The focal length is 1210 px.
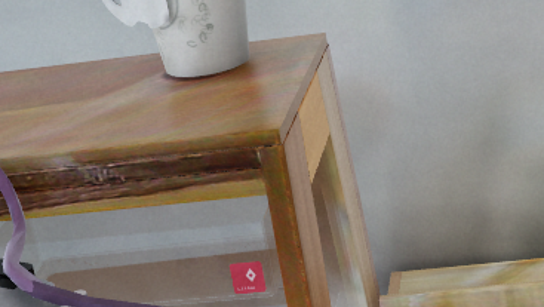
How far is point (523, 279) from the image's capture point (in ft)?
3.04

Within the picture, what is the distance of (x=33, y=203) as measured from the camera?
670 millimetres

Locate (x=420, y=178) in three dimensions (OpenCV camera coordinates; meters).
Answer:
(0.118, 0.020, 0.961)

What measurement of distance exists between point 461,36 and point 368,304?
0.22 metres

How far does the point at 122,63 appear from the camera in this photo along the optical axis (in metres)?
0.82

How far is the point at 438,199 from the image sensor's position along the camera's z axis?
0.96 m

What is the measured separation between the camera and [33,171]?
66.4 cm

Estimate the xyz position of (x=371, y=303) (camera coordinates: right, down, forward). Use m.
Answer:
(0.074, 0.111, 0.889)

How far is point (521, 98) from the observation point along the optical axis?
925 millimetres

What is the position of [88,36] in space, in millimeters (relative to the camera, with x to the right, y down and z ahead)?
(-144, -92, 962)

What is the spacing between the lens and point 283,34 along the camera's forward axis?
937 mm

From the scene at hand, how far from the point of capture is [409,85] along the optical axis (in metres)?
0.94

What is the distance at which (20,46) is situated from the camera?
0.97m
